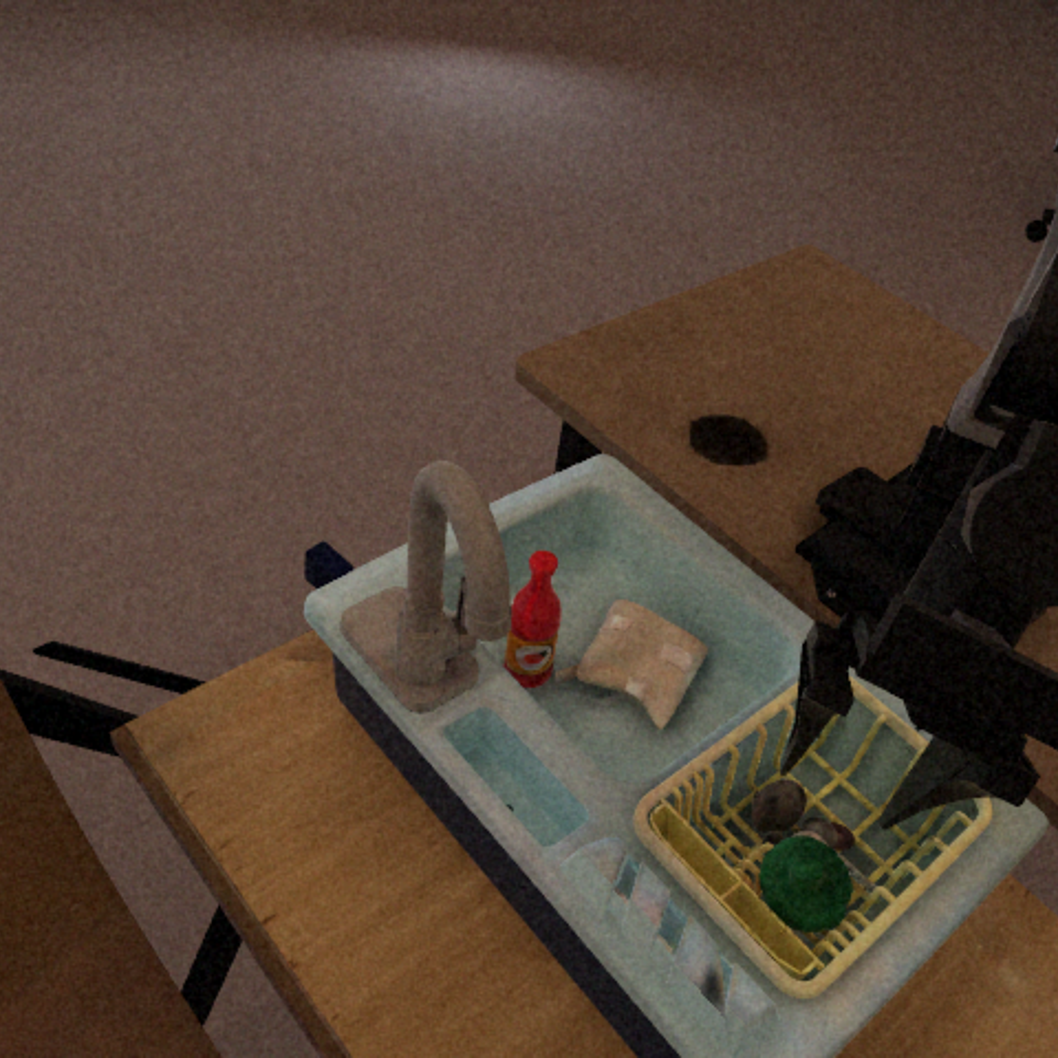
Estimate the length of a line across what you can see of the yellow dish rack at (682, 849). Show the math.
Actual size ≈ 13.1 cm
Opposite edges: (726, 736), (902, 912)
Size in pixels = √((902 − 726)² + (912 − 736)²) = 249 px
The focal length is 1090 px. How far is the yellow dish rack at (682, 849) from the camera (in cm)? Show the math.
Depth = focal length × actual size / size in pixels = 1090 × 13.1 / 249 = 57.3 cm
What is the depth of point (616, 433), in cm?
100.9
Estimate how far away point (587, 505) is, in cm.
78.9
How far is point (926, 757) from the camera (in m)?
0.580
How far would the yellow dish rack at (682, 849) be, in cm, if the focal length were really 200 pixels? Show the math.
Depth = focal length × actual size / size in pixels = 200 × 13.1 / 249 = 10.5 cm
